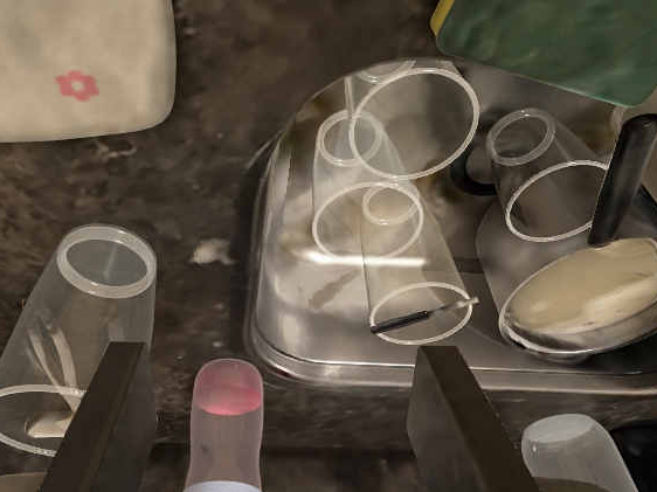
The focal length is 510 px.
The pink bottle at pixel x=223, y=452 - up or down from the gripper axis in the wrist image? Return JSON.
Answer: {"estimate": "down"}
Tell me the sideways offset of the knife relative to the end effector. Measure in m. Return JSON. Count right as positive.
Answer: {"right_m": 0.113}
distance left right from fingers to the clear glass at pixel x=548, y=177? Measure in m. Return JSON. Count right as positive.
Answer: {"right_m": 0.249}
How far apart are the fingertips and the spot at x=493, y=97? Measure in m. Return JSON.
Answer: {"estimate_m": 0.413}
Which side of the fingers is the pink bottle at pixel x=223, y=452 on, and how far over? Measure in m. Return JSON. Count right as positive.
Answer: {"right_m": -0.036}
